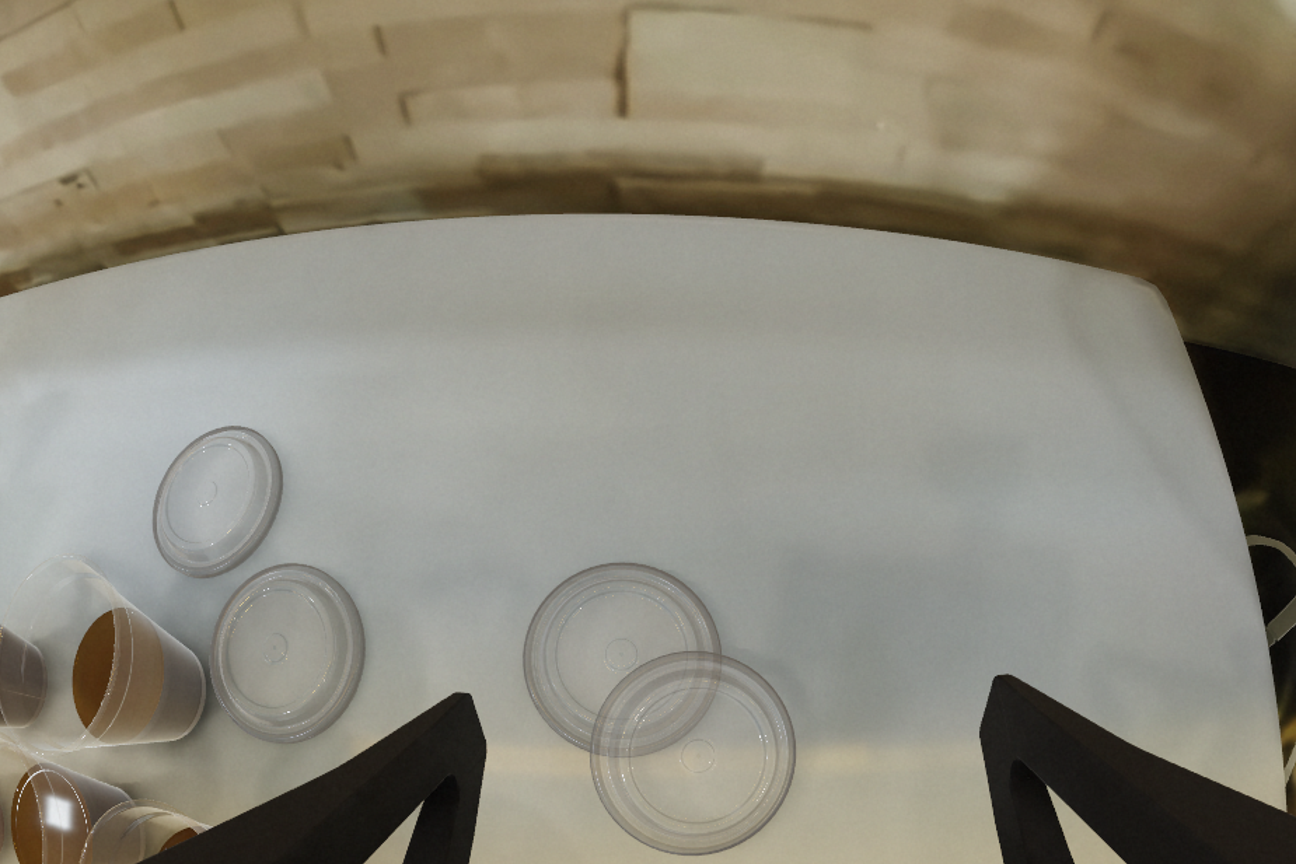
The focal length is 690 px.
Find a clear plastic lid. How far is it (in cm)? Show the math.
Position in the image: (639, 759)
Edge pixels: (590, 753), (795, 753)
Size in pixels = 795 - 590 = 205 px
True size ≈ 9.3 cm
Depth = focal length · true size / size in pixels = 690 · 9.3 / 205 = 31.3 cm
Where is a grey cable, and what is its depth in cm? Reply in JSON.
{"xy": [1277, 626], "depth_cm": 36.9}
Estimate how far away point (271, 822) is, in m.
0.064
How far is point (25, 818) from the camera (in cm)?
20.5
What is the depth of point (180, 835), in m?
0.218
